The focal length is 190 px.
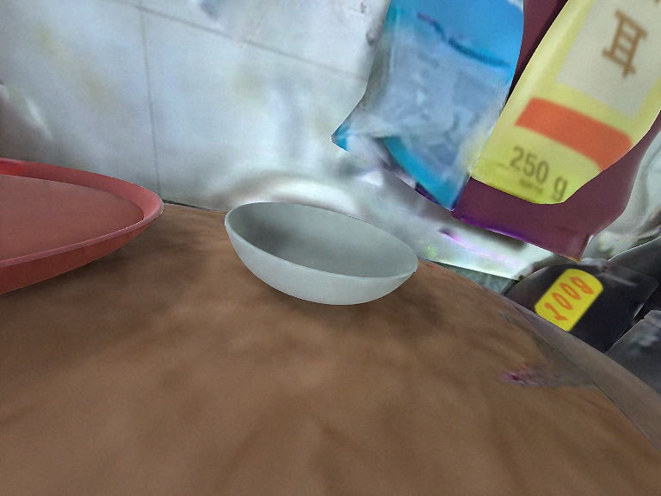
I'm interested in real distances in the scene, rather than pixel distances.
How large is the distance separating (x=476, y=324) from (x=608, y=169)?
233 millimetres

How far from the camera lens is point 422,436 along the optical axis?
0.066m

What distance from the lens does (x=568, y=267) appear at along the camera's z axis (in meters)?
0.271

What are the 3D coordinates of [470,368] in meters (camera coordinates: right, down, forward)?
(0.072, 0.062, 0.099)

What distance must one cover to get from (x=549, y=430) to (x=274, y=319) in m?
0.126

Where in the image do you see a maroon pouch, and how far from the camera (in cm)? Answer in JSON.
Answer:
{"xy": [571, 224], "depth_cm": 21.2}

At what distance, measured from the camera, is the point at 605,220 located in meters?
0.215

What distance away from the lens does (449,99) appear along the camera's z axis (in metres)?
0.173

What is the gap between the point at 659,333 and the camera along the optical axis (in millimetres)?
228

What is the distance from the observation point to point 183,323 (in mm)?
83

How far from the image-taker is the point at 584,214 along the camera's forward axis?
0.684ft

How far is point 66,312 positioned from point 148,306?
24mm

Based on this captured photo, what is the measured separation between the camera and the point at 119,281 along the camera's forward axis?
0.095 metres

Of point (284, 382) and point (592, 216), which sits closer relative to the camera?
point (284, 382)

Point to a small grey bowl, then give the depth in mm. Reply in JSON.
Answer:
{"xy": [297, 238], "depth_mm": 184}

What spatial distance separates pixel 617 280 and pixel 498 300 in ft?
0.695

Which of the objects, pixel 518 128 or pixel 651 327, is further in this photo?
pixel 651 327

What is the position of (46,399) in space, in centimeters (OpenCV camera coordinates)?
(-7.8, 4.1, 5.2)

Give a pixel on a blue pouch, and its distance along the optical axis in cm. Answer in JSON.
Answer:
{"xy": [416, 120], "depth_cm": 18.0}

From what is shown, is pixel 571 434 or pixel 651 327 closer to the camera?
pixel 571 434
